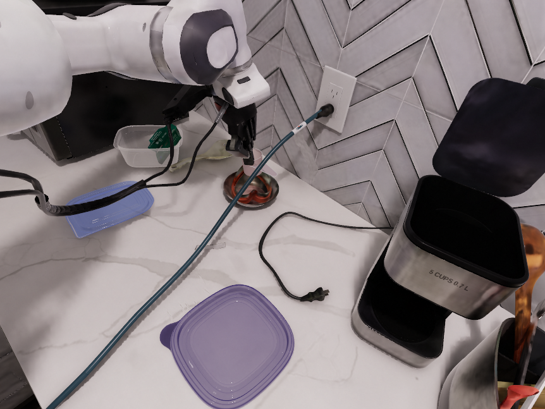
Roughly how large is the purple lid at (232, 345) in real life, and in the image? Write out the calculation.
Actual span: about 16.8 cm
Edge pixels: (202, 301), (263, 390)
Span in the image = sqrt((263 - 202)^2 + (390 - 301)^2) = 108 px
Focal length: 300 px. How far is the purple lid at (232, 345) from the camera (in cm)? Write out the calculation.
Depth = focal length * actual span / span in the image = 300 * 16.8 / 108 = 46.7 cm
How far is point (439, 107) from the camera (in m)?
0.52
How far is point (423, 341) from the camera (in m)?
0.48
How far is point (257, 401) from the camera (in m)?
0.43
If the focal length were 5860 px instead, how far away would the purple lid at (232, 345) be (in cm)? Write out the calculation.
Depth = focal length * actual span / span in the image = 5860 * 16.8 / 108 = 911.6 cm
